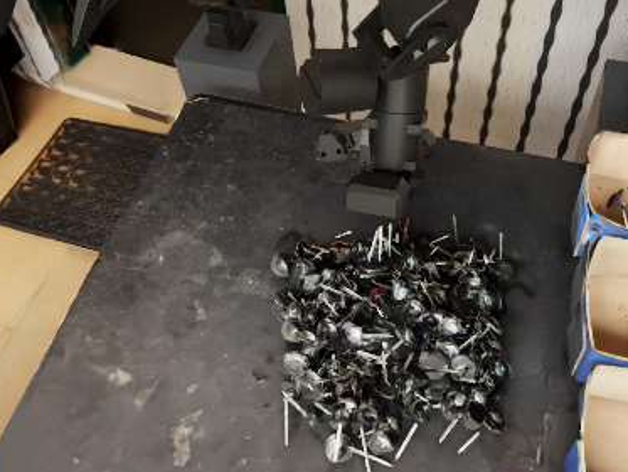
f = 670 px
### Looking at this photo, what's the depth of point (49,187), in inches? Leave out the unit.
74.3

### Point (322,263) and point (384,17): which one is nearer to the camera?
point (384,17)

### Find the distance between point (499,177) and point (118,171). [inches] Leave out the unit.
52.1

